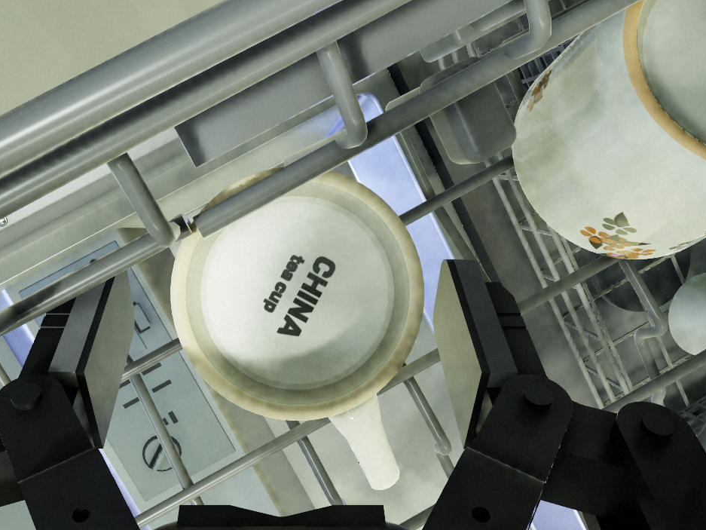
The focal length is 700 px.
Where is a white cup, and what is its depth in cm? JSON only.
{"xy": [267, 298], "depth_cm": 14.6}
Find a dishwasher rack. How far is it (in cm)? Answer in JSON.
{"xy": [602, 338], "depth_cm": 50.7}
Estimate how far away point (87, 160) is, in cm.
8.7
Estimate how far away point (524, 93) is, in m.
0.216
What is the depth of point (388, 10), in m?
0.090
